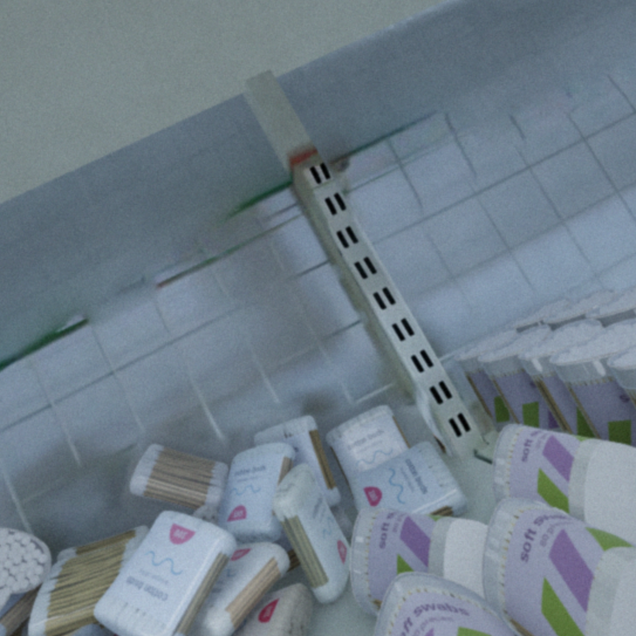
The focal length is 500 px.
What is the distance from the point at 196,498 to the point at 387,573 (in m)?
0.172

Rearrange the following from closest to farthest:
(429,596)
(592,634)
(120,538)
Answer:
1. (592,634)
2. (429,596)
3. (120,538)

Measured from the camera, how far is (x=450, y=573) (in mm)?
263

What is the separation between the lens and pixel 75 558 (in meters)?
0.378

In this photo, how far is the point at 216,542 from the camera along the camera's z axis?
0.326 metres

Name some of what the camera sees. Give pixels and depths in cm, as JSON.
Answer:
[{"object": "heart swab container", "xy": [628, 615], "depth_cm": 19.3}, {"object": "swab pack", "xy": [316, 553], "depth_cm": 35.1}]

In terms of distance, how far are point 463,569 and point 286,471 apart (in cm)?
16.8

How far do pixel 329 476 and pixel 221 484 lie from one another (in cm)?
8.9

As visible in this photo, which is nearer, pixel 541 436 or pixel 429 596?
pixel 429 596

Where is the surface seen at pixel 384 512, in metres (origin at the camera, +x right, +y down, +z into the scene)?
(0.038, 0.116, 0.317)

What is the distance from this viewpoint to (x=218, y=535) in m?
0.330

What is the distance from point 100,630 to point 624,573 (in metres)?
0.287

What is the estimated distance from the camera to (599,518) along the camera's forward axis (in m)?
0.274

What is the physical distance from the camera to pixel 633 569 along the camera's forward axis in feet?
0.639

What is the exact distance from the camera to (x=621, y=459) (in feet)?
0.922

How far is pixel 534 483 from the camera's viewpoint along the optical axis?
12.09 inches

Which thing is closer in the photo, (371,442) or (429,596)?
(429,596)

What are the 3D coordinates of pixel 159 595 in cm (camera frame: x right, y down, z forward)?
(-9.5, 16.4, 30.4)
